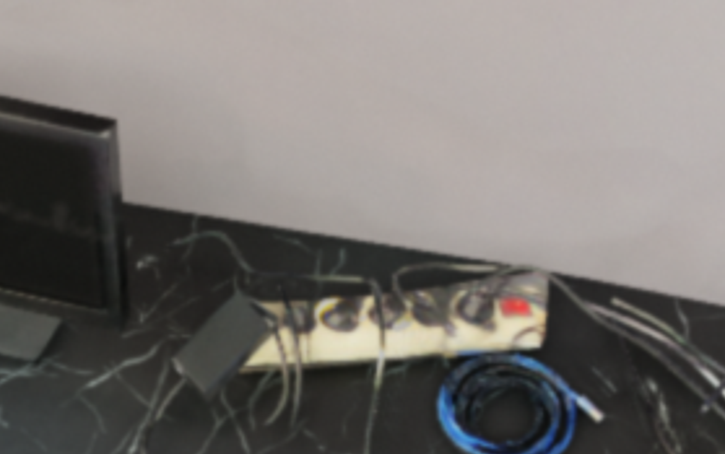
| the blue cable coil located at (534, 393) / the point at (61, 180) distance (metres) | 0.49 |
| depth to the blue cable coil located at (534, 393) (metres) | 1.21 |
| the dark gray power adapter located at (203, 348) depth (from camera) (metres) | 1.18 |
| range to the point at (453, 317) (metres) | 1.23 |
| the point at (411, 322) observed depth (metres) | 1.21 |
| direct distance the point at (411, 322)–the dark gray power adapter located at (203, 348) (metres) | 0.20 |
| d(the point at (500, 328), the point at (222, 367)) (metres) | 0.27 |
